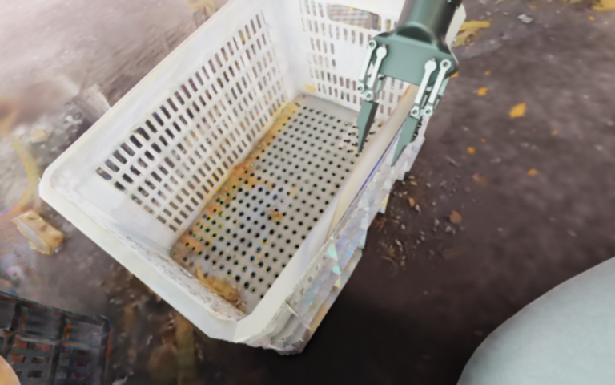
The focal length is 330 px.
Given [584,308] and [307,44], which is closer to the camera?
[584,308]

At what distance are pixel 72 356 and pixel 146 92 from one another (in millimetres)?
424

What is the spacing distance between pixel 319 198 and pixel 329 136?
0.155m

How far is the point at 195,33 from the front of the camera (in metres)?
0.515

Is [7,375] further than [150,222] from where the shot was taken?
No

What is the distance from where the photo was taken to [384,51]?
0.333m

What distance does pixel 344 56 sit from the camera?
25.41 inches

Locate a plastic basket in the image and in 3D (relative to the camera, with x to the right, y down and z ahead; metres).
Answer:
(67, 178), at (-0.315, -0.018, 0.433)

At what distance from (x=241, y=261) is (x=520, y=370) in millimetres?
450

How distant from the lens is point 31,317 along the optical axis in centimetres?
46.6

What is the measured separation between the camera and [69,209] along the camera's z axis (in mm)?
382

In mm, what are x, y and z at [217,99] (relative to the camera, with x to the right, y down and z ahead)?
(-164, -170, 600)

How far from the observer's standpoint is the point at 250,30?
0.597 meters

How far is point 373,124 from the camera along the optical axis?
728 mm

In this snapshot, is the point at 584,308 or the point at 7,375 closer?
the point at 7,375

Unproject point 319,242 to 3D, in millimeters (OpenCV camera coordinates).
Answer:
(12, 50, 329)

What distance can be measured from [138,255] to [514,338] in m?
0.382

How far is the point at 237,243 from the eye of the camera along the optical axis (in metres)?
0.634
